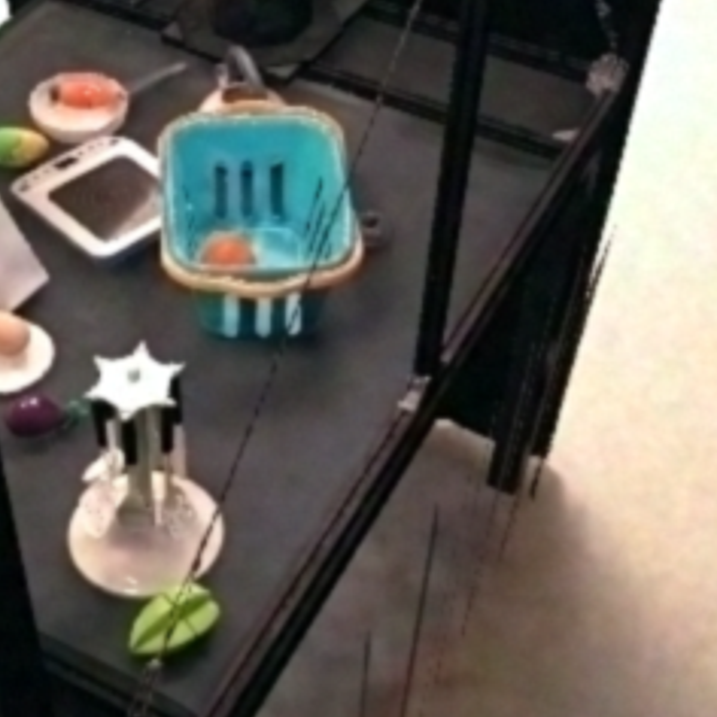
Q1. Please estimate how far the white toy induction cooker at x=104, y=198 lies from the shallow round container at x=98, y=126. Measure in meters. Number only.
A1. 0.18

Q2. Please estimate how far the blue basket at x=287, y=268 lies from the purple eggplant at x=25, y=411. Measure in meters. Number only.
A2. 0.28

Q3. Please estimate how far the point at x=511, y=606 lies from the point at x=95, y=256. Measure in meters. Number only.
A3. 0.97

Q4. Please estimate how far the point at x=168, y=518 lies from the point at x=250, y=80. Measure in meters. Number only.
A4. 0.55

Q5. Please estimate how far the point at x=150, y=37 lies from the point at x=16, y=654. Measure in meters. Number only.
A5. 1.22

